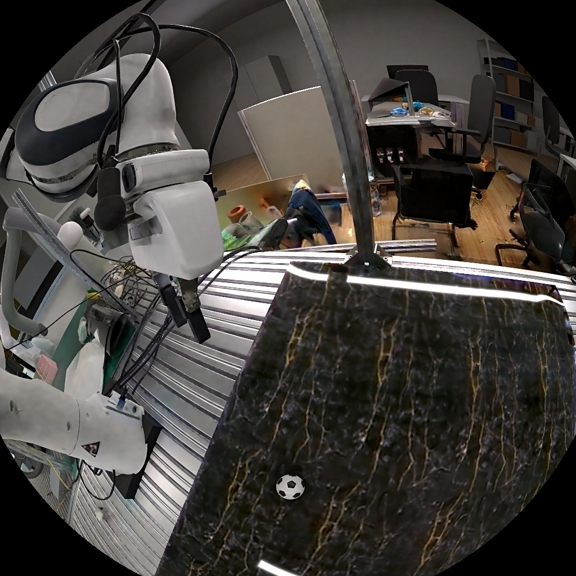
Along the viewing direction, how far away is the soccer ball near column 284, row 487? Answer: ~191 mm.
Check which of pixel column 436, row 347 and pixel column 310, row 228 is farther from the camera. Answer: Pixel column 310, row 228.
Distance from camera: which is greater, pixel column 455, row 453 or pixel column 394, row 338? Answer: Pixel column 394, row 338.
